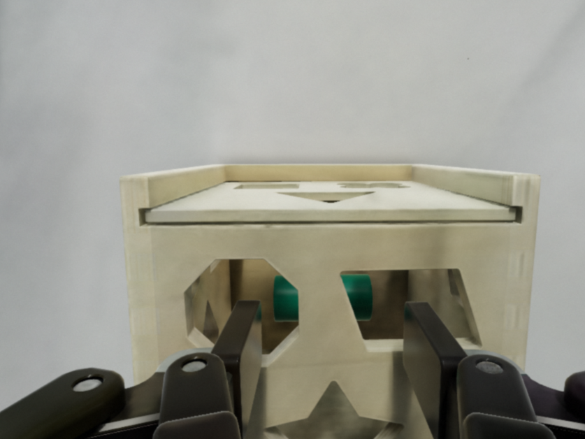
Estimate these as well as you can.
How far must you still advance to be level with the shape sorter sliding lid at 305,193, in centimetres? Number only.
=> 7.4
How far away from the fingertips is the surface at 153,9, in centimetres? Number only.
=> 23.4
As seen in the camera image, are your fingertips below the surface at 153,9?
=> yes
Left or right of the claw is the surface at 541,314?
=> right
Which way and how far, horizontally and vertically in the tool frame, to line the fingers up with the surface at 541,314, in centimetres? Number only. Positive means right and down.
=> (15.8, 6.2)
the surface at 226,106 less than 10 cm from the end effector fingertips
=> no
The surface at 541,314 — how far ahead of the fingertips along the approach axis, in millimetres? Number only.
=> 155
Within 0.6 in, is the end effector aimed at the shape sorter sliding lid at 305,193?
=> no
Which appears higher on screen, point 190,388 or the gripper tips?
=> the gripper tips
